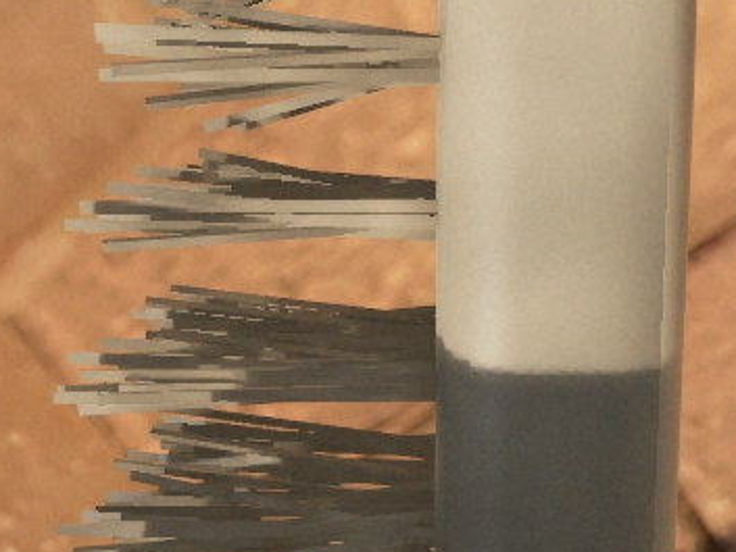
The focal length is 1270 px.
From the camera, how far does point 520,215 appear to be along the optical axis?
0.215 ft

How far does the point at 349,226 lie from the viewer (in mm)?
69

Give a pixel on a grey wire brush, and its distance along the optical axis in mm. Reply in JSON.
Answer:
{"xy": [516, 259], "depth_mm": 66}

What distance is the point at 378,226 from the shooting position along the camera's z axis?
6.9 cm

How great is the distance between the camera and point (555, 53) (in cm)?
6.4

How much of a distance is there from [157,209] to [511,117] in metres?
0.02

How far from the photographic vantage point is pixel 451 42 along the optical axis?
66mm

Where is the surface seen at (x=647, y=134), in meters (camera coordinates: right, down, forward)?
(0.014, -0.007, 0.065)

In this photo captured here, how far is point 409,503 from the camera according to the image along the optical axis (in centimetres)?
7.8

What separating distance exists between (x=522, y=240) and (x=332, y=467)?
1.05 inches

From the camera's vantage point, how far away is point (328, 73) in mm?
68

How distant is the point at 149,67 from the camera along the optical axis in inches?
2.56

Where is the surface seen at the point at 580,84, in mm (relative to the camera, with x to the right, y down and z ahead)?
(11, -10, 64)
